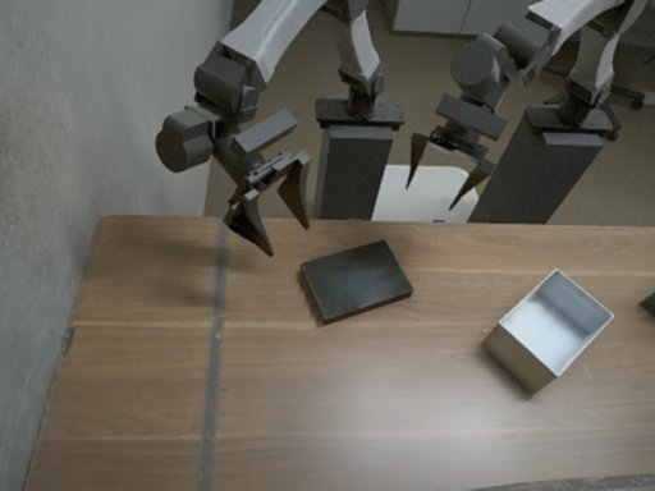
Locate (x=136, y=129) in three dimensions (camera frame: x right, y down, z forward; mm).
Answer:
(-429, -260, 1100)

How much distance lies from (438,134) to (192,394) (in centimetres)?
51.9

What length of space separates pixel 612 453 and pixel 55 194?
0.907 meters

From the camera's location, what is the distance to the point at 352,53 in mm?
872

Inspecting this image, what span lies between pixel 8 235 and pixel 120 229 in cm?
27.5

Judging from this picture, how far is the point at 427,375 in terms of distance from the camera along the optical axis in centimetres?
77.1

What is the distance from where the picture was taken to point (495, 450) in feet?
2.342

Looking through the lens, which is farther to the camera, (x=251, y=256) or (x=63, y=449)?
(x=251, y=256)

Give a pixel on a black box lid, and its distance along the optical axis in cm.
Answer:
(337,299), 80.7 cm

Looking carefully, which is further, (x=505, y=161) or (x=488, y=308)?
(x=505, y=161)

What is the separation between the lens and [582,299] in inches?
31.76

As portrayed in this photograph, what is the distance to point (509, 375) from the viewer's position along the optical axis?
78.4 cm

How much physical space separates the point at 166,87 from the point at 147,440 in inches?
40.00

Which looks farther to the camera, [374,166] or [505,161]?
[505,161]

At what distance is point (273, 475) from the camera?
26.25 inches

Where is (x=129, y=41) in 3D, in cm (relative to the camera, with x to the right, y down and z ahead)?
(-42.1, -43.5, 104.6)

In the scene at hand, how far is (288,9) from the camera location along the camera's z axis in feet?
2.115

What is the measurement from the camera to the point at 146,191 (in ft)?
3.901

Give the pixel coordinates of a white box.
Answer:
(553, 335)
